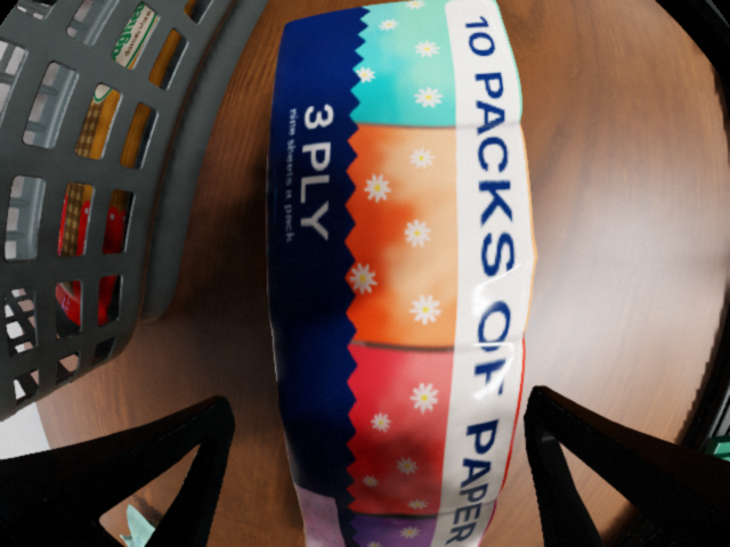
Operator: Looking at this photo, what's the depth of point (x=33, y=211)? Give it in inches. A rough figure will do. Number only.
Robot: 6
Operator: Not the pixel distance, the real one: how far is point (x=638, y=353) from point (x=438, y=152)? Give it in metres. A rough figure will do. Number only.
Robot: 0.14
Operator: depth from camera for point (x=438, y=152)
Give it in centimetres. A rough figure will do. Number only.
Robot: 7
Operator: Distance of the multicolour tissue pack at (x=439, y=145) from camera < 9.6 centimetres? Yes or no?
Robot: yes
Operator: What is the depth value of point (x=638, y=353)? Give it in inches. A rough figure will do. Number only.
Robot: 4
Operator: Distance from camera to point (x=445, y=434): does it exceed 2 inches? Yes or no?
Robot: yes
